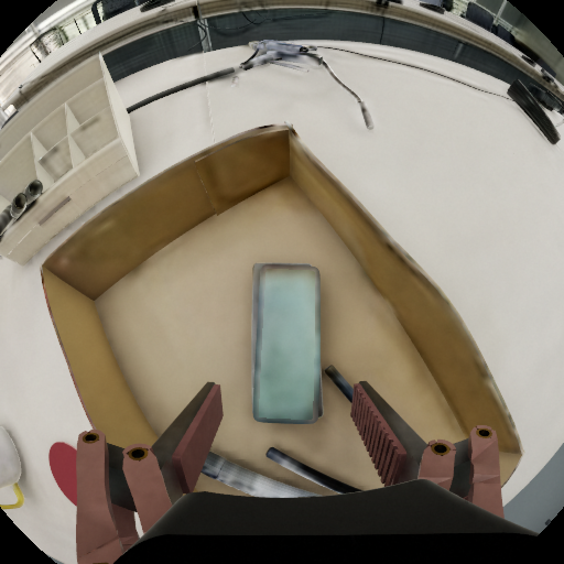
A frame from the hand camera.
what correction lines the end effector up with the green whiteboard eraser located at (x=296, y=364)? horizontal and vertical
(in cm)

right 0.7 centimetres / up 0.8 centimetres

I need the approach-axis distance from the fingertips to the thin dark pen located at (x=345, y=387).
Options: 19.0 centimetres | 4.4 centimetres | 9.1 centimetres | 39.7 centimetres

4.4 centimetres

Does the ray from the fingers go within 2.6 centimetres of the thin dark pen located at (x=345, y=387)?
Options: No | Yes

No

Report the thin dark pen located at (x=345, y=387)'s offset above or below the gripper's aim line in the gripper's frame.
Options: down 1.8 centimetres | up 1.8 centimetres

down 1.8 centimetres

